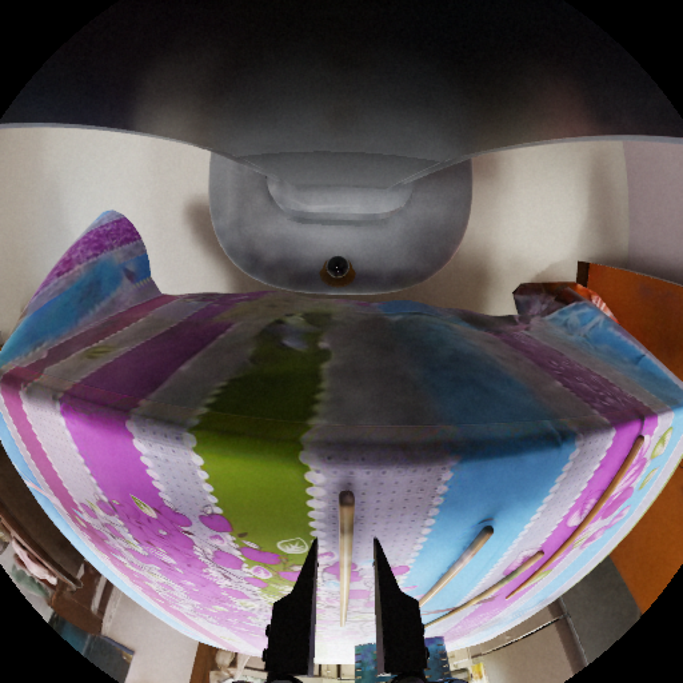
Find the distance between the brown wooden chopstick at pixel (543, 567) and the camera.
0.148m

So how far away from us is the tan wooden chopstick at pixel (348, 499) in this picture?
0.095m

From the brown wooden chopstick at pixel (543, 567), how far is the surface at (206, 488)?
0.287m

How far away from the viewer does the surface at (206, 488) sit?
0.104m

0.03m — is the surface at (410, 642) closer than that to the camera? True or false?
False

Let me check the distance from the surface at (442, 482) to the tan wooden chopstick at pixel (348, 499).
0.040m

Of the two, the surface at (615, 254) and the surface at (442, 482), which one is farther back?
The surface at (615, 254)

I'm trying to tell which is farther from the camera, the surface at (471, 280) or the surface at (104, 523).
The surface at (471, 280)

